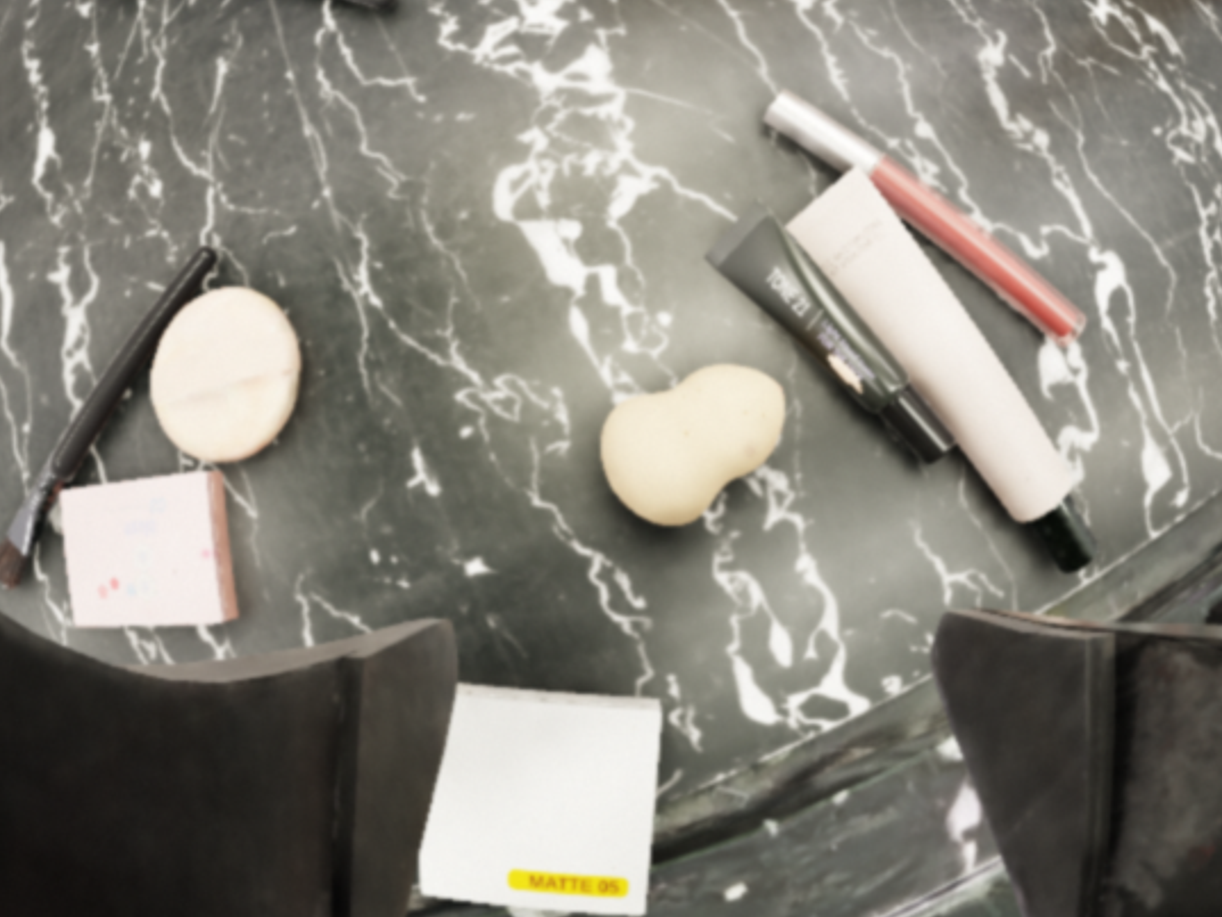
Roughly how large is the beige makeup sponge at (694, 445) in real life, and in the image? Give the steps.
Physical size ≈ 5.4 cm
Endpoints: (609, 480), (784, 409)
Apparent size = √((784 - 609)² + (480 - 409)²) = 189 px
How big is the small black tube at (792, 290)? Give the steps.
Physical size ≈ 7.4 cm
Endpoints: (729, 227), (897, 395)
Apparent size = √((897 - 729)² + (395 - 227)²) = 238 px
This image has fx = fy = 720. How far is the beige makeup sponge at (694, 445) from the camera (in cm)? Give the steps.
Distance = focal length · physical size / apparent size = 720 · 5.4 / 189 = 20.6 cm
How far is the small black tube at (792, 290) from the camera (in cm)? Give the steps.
Distance = focal length · physical size / apparent size = 720 · 7.4 / 238 = 22.4 cm
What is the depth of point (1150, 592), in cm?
23.4
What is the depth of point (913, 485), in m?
0.22
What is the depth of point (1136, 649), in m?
0.07
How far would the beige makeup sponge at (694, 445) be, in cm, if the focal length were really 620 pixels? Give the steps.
Distance = focal length · physical size / apparent size = 620 · 5.4 / 189 = 17.7 cm
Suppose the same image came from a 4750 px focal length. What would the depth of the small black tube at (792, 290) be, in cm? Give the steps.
Distance = focal length · physical size / apparent size = 4750 · 7.4 / 238 = 147.7 cm
